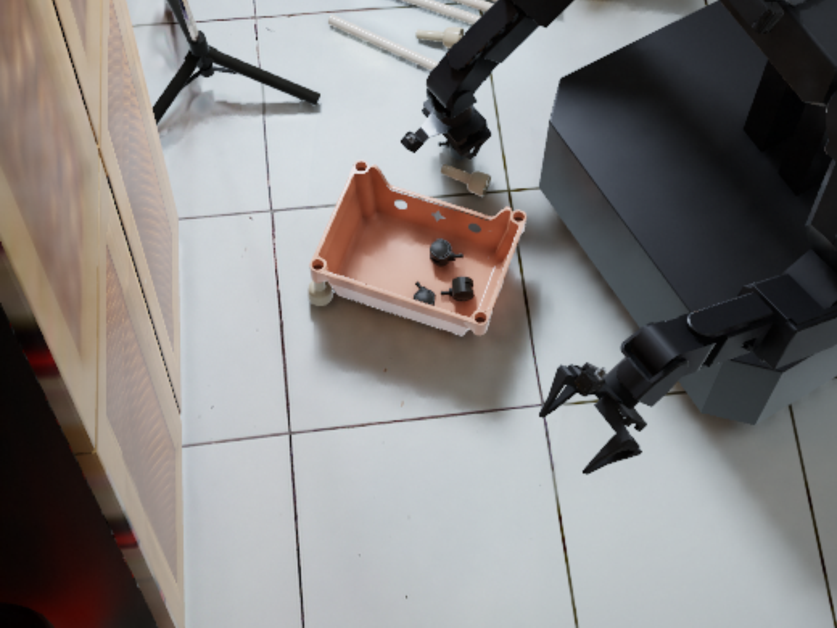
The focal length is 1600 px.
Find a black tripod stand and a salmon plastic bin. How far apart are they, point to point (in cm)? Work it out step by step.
Black tripod stand: at (197, 52), depth ≈ 273.1 cm
Salmon plastic bin: at (382, 255), depth ≈ 270.0 cm
Gap across the image ≈ 47.1 cm
Depth gap = 273.1 - 270.0 = 3.1 cm
Distance = √(gap across the image² + depth gap²) = √(47.1² + 3.1²) = 47.2 cm
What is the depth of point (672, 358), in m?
2.068
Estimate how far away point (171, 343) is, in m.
2.409
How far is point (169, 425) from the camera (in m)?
2.304
